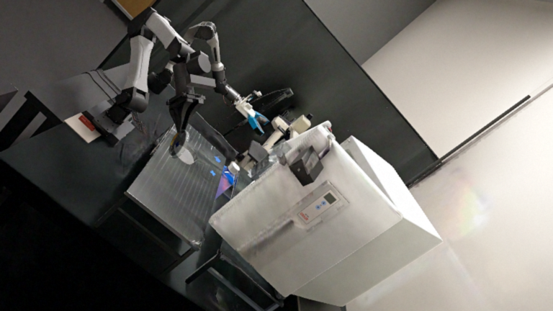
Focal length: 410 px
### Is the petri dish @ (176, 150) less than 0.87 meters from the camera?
no

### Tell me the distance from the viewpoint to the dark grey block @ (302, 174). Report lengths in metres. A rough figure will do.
around 1.0 meters

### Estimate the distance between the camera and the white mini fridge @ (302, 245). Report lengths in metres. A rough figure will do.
around 1.2 meters

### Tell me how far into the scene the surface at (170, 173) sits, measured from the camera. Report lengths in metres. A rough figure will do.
around 1.3 meters

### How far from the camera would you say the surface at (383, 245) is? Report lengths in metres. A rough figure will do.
around 1.2 meters

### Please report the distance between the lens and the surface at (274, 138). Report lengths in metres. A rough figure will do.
around 2.1 meters

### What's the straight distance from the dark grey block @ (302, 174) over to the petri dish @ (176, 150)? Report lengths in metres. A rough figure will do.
around 0.4 meters

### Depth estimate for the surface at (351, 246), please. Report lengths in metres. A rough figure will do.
around 1.2 meters

